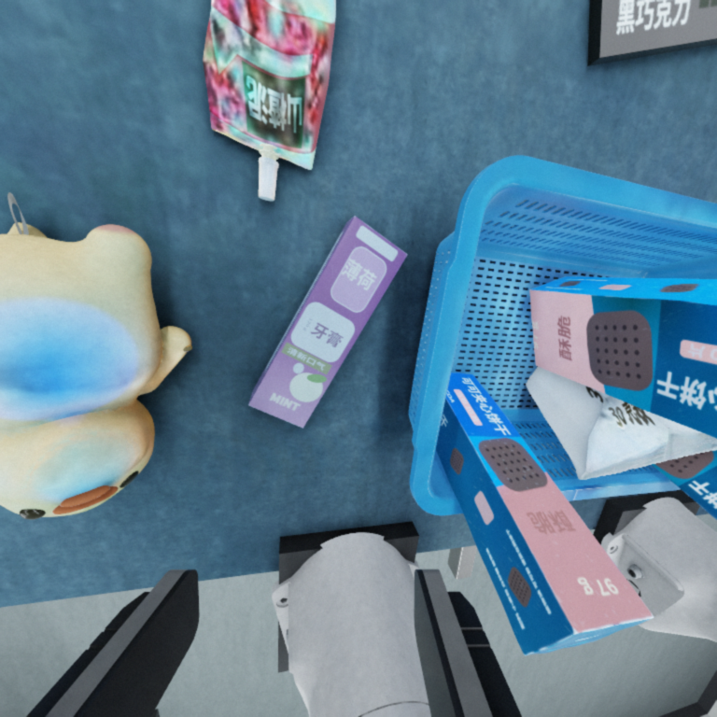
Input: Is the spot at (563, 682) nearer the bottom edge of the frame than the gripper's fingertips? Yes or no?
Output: Yes.
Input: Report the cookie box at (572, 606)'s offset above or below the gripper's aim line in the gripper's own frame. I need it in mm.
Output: You'd move 58 mm down.
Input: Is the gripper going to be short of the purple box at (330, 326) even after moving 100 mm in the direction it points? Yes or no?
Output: yes
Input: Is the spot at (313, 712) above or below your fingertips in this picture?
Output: The spot at (313, 712) appears below the fingertips in the picture.
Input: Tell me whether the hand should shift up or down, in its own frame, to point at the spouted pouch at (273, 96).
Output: The gripper should go up.
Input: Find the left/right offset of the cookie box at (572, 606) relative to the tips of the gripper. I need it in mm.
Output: Should be 126 mm to the right.
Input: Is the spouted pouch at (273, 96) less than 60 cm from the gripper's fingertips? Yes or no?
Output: yes
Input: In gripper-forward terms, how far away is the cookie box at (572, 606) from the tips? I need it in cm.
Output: Still 5.7 cm.
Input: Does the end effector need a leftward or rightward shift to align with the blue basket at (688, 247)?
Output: That's right.
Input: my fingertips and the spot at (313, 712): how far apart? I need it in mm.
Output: About 271 mm straight-line.
